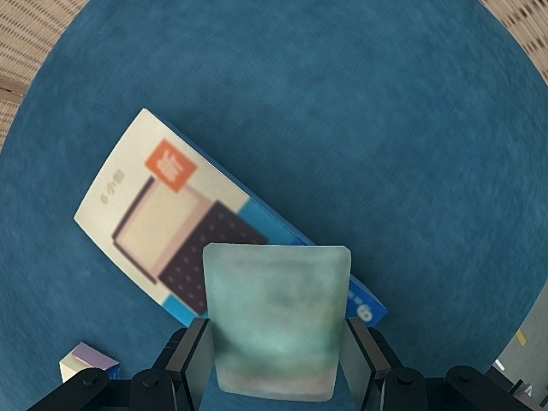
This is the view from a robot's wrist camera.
the depth at the spot at (55, 61)? Answer in cm. No need to be exact. Say it as you would aloud.
Answer: eighteen centimetres
the depth at the pale green small packet located at (298, 337)? Answer in cm. No need to be exact. Say it as you would aloud.
Answer: nine centimetres
the depth at the spot at (442, 26)? Answer in cm. No need to be exact. Say it as you would aloud.
Answer: eighteen centimetres
the depth at the spot at (71, 270)? Answer in cm. No need to be exact. Say it as you would aloud.
Answer: twenty centimetres
the depth at the spot at (406, 289)? Answer in cm. No need to be exact. Say it as you would aloud.
Answer: twenty centimetres
